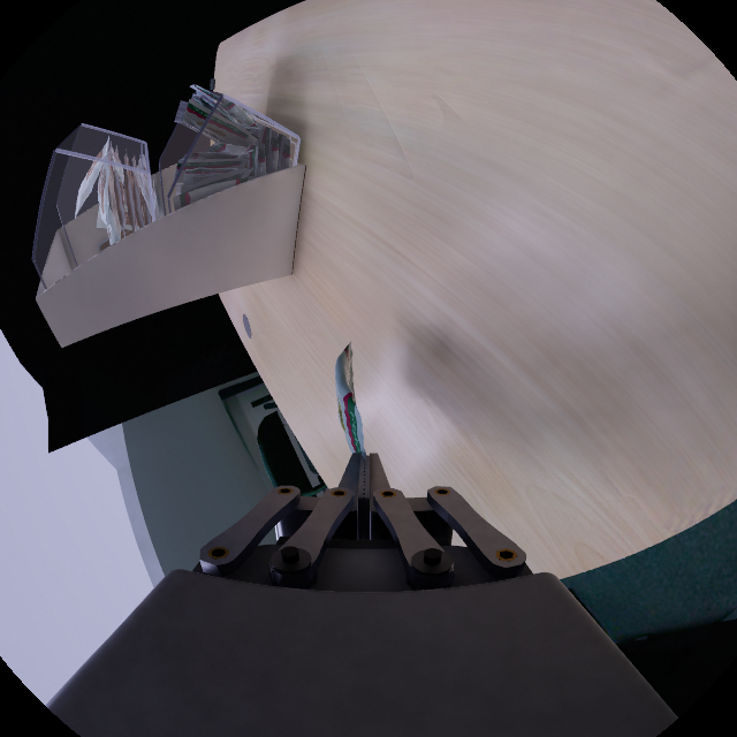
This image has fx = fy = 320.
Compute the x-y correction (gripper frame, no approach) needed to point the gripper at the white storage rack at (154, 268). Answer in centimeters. 18.0cm left, then 14.0cm up.
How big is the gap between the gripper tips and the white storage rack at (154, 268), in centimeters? 23.6cm.
